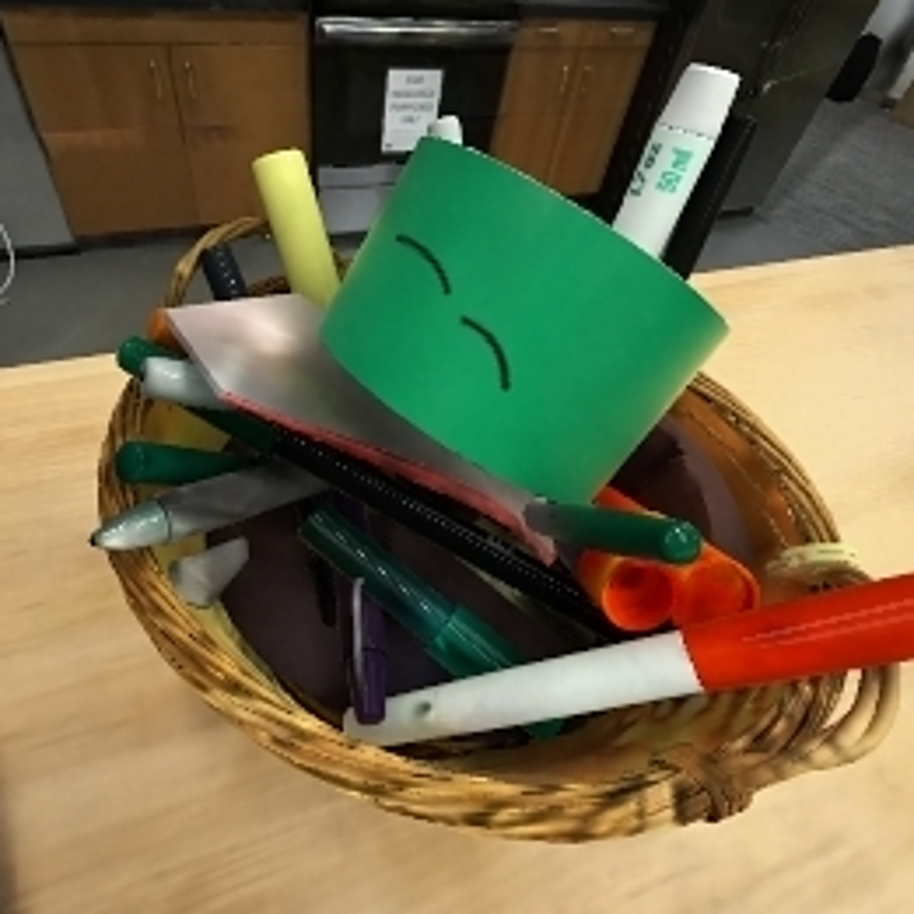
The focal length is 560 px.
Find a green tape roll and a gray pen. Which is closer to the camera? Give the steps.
Green tape roll: pixel (499, 260), depth ≈ 9.9 cm
Gray pen: pixel (239, 499), depth ≈ 12.5 cm
Comparison: 9.9 < 12.5
Closer to the camera: green tape roll
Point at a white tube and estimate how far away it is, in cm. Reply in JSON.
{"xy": [656, 187], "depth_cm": 15.0}
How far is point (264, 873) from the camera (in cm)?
17.4
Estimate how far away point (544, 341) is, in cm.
10.0
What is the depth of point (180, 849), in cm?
17.7
